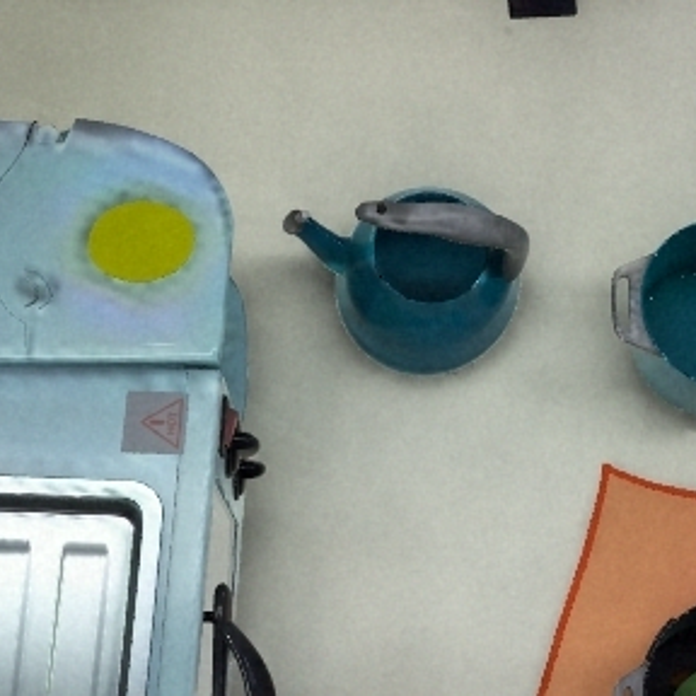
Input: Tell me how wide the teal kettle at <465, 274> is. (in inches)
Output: It measures about 5.1 inches.
